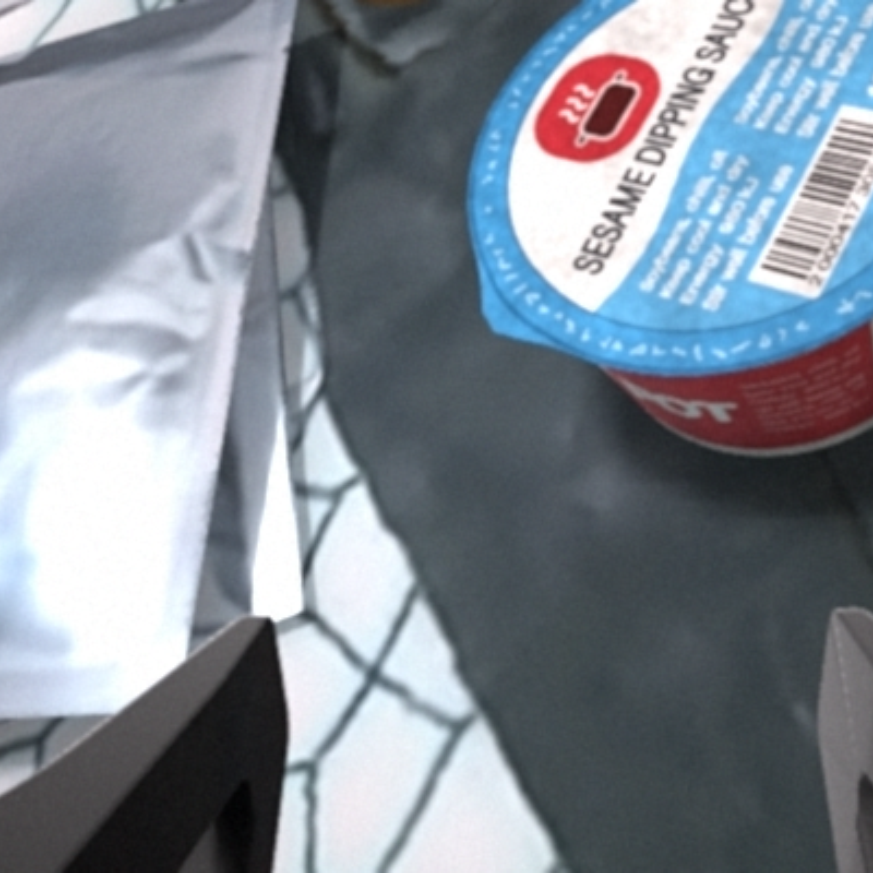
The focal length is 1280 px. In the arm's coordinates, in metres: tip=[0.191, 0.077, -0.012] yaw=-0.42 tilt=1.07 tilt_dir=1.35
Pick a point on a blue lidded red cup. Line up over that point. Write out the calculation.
Blue lidded red cup: at (791, 304)
Going straight down, the gripper lands at: (754, 838)
Gap right in the image ≈ 0.020 m
Gap up in the image ≈ 0.060 m
Image right, in the arm's axes = (cos(yaw), sin(yaw)) = (cos(-0.42), sin(-0.42)) = (0.913, -0.408)
Image up, in the arm's axes = (-sin(yaw), cos(yaw)) = (0.408, 0.913)
Move = gap right × image right + gap up × image up = 0.020 × (0.913, -0.408) + 0.060 × (0.408, 0.913) = (0.043, 0.047) m
Target = tip + move = (0.191, 0.077) + (0.043, 0.047) = (0.234, 0.124) m
Distance to move = √(0.043² + 0.047²) = 0.064 m
Lined up before the move (within 0.02 m)? 0.064 ≥ 0.02, so no
